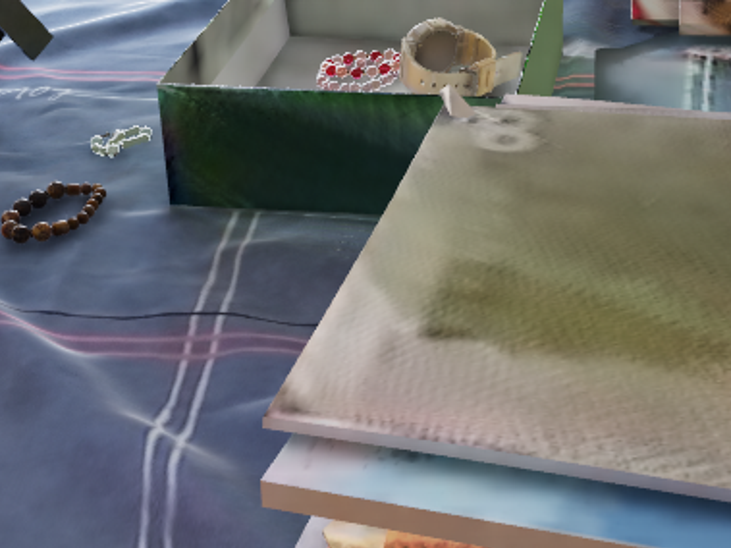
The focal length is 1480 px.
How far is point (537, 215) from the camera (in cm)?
56.8
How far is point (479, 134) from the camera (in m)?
0.636
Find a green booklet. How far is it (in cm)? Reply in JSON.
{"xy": [687, 342], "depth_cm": 48.6}
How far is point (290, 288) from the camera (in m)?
0.773
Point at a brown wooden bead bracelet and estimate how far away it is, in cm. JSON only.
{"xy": [41, 228], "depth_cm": 82.9}
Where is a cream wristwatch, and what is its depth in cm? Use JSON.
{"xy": [436, 39], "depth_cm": 97.8}
